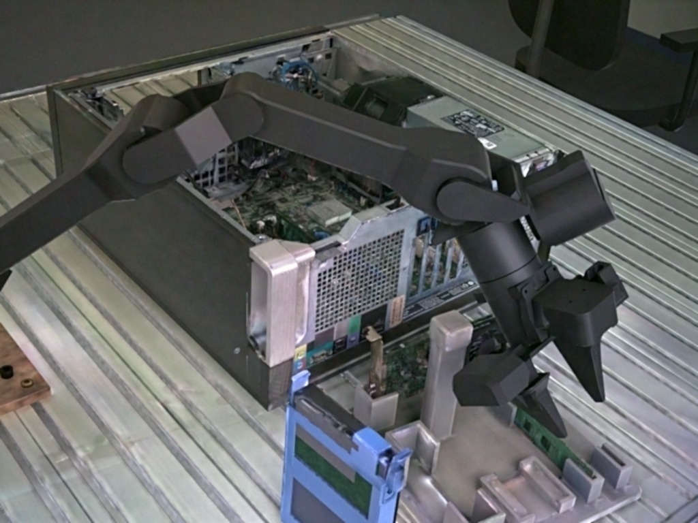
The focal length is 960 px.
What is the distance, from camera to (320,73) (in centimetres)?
134.3

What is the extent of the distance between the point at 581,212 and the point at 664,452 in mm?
305

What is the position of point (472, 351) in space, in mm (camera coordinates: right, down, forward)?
(126, 92, 980)

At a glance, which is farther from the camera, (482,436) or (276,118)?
(482,436)

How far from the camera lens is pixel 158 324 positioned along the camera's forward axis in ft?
3.538

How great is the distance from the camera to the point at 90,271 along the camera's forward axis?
113.5 centimetres

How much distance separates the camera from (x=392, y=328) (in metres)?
1.048

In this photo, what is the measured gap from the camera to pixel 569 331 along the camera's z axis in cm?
78.4

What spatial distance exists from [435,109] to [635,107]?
4.909 feet

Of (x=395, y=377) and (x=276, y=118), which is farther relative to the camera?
(x=395, y=377)

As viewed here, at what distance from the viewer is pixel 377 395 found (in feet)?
3.020

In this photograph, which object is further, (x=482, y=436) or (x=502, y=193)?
(x=482, y=436)

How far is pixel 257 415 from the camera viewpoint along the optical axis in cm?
95.1

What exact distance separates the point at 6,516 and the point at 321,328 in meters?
0.351

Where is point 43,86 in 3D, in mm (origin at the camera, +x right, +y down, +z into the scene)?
(-492, -283, 1552)

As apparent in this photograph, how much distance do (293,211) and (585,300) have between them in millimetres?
515

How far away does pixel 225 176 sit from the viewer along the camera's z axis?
1.297 m
